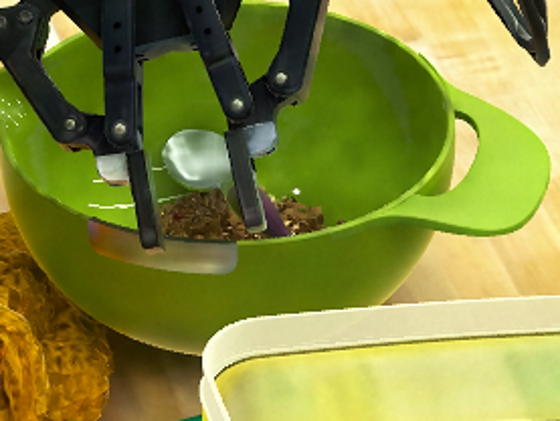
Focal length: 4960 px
Work out which of the yellow plastic container seen at [375, 385] and point [472, 132] is closer to the camera.
Answer: the yellow plastic container seen at [375, 385]
Work out how far the yellow plastic container seen at [375, 385] is from point [474, 387].
Answer: 0.04 m
Estimate the distance from the camera to point [514, 71].
Answer: 2.23 m
